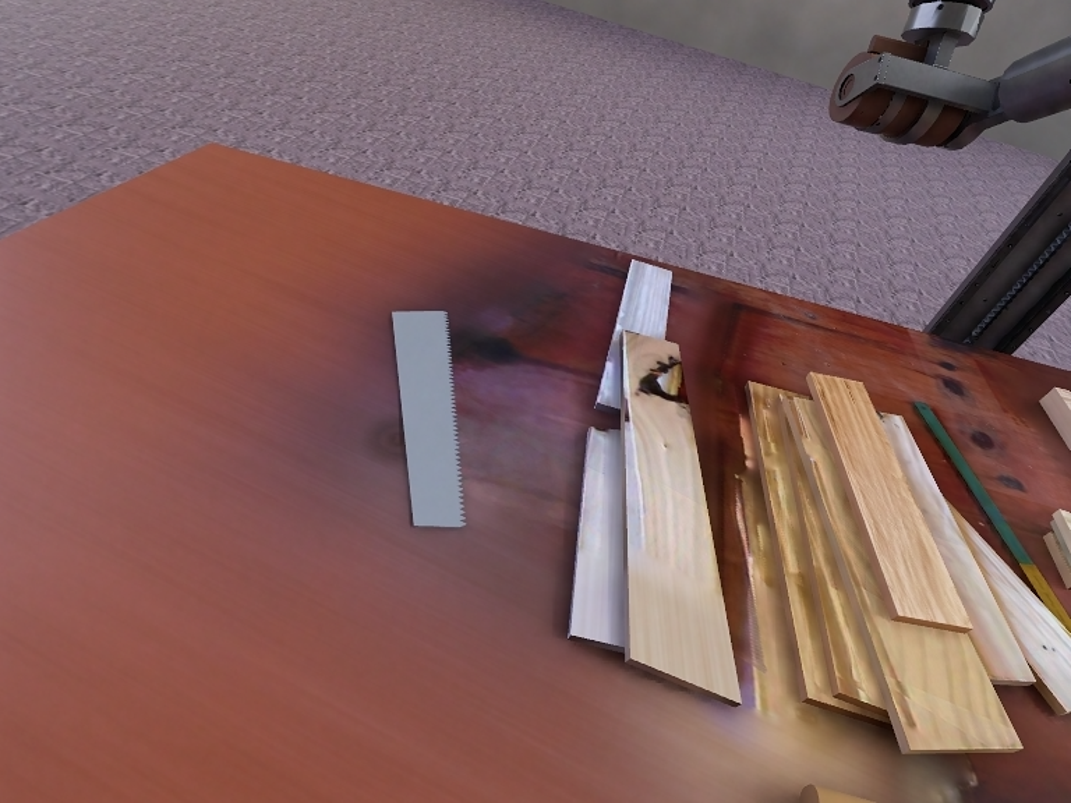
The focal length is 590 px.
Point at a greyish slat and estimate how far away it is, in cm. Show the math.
Location: (598, 547)
Endpoints: (577, 540), (623, 540)
Apparent span = 623 - 577 = 46 px
True span ~ 2.8 cm
Distance from the camera = focal length * true span / apparent span = 590 * 2.8 / 46 = 35.9 cm
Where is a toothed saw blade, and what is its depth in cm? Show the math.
Location: (431, 409)
Endpoints: (403, 421), (453, 417)
Apparent span = sqrt((453 - 403)**2 + (421 - 417)**2) = 50 px
True span ~ 3.4 cm
Distance from the camera = focal length * true span / apparent span = 590 * 3.4 / 50 = 40.1 cm
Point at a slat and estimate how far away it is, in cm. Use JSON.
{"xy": [806, 675], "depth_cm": 31.6}
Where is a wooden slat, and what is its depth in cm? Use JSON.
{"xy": [939, 697], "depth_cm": 30.6}
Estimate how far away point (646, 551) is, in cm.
34.5
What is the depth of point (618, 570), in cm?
34.0
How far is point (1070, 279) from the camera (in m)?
1.00
